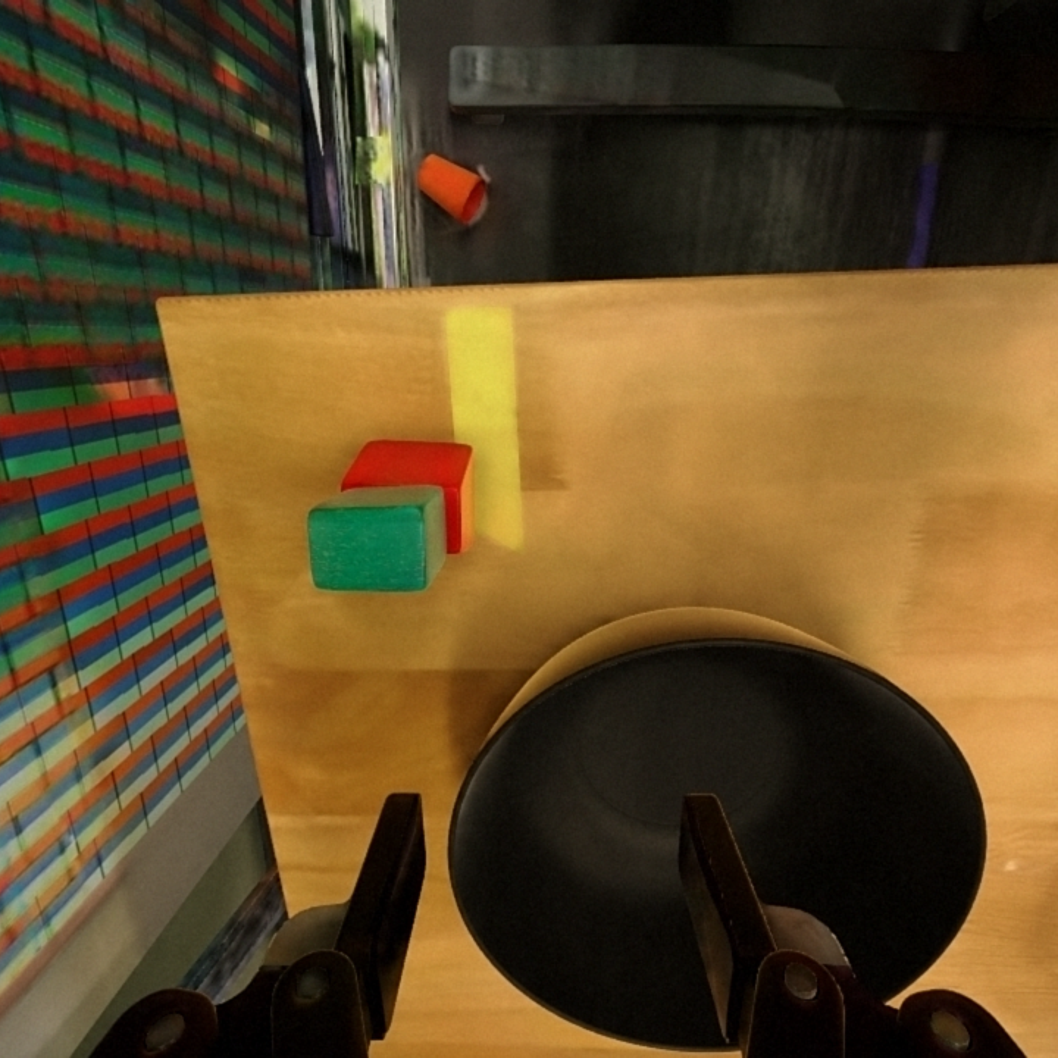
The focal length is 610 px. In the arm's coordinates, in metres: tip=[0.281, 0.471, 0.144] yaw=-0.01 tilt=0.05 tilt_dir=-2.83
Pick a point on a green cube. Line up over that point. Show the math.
Green cube: at (346, 531)
Where the gripper would land: (558, 672)
Error right in the image ≈ -0.059 m
Error up in the image ≈ 0.052 m
Image right, in the arm's axes = (cos(yaw), sin(yaw)) = (cos(-0.01), sin(-0.01)) = (1.000, -0.010)
Image up, in the arm's axes = (-sin(yaw), cos(yaw)) = (0.010, 1.000)
Move = error right · image right + error up · image up = -0.059 · (1.000, -0.010) + 0.052 · (0.010, 1.000) = (-0.058, 0.053) m
New position = tip + move = (0.281, 0.471) + (-0.058, 0.053) = (0.223, 0.524) m
Distance to move = √((-0.058)² + 0.053²) = 0.079 m
Lined up already (within 0.02 m)? 0.079 ≥ 0.02, so no
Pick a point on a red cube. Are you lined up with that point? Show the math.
Red cube: at (372, 459)
Where the gripper would land: (558, 672)
Error right in the image ≈ -0.067 m
Error up in the image ≈ 0.062 m
Image right, in the arm's axes = (cos(yaw), sin(yaw)) = (cos(-0.01), sin(-0.01)) = (1.000, -0.010)
Image up, in the arm's axes = (-sin(yaw), cos(yaw)) = (0.010, 1.000)
Move = error right · image right + error up · image up = -0.067 · (1.000, -0.010) + 0.062 · (0.010, 1.000) = (-0.066, 0.063) m
New position = tip + move = (0.281, 0.471) + (-0.066, 0.063) = (0.215, 0.534) m
Distance to move = √((-0.066)² + 0.063²) = 0.091 m
Lined up (within 0.02 m)? 0.091 ≥ 0.02, so no
